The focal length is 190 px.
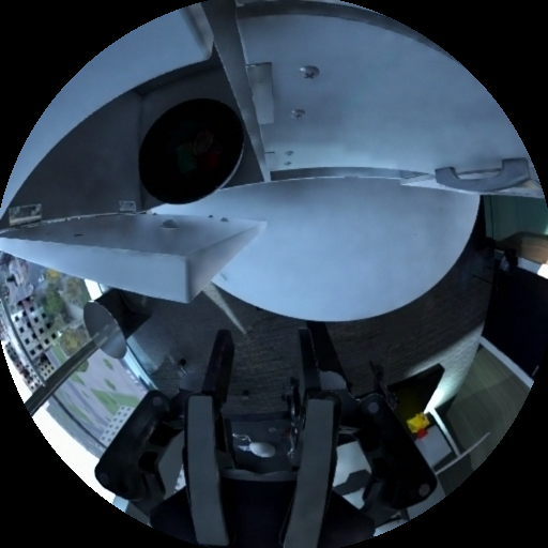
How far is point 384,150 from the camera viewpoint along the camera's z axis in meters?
0.119

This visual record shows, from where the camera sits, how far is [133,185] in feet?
0.862

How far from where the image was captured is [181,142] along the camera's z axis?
0.256 meters

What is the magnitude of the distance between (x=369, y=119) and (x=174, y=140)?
1.045 feet

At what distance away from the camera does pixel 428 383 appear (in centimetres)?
32.7

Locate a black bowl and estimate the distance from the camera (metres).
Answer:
(152,160), 0.236 metres

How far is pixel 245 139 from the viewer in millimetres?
262

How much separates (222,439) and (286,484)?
40 mm

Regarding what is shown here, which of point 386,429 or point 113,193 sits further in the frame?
point 113,193

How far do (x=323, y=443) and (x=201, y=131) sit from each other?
1.272ft

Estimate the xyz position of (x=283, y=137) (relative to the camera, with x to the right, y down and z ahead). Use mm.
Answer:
(6, -84, 100)

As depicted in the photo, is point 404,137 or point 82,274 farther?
point 404,137

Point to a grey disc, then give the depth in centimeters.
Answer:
(105,316), 89.5 centimeters

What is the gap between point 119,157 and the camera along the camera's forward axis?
213 mm

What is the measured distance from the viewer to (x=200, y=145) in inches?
9.64

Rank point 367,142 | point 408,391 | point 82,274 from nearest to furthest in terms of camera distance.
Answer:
point 82,274 < point 367,142 < point 408,391

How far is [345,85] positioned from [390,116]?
0.039 meters

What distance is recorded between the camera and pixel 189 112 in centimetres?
21.2

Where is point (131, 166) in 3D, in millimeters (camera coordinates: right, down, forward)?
(-261, -197, 248)

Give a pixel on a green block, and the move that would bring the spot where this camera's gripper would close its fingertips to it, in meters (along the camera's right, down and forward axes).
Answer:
(185, 164), offset (-0.133, -0.209, 0.139)
